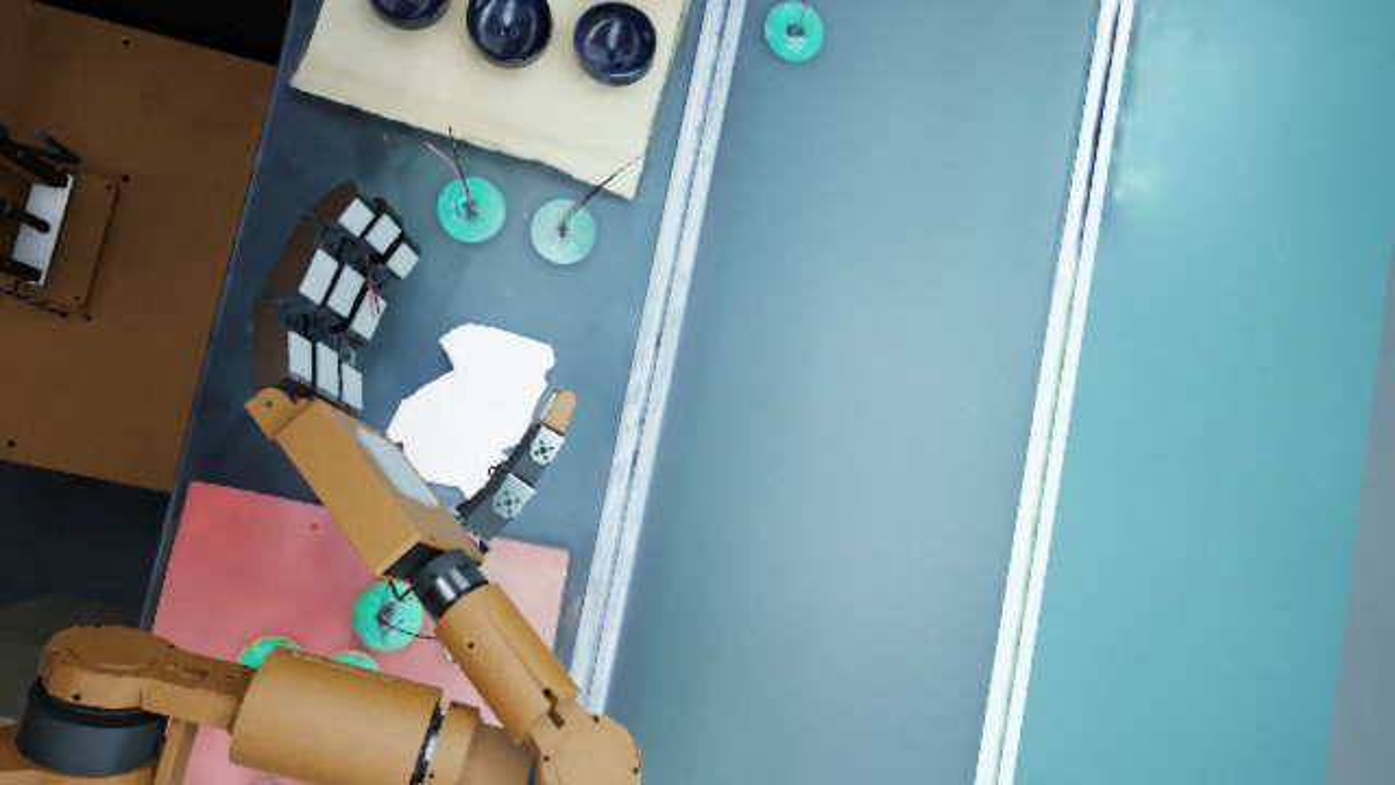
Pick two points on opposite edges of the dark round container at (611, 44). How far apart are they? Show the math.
True size ~ 7.6 cm
Opposite edges: (573, 44), (656, 44)
Size in the image = 656 - 573 = 83 px
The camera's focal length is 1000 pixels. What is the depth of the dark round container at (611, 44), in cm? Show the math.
Depth = focal length * true size / size in the image = 1000 * 7.6 / 83 = 91.6 cm
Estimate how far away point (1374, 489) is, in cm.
197.3
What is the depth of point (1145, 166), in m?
1.040
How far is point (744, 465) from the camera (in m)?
0.943
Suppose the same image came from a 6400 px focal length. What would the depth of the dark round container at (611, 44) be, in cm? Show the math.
Depth = focal length * true size / size in the image = 6400 * 7.6 / 83 = 586.0 cm
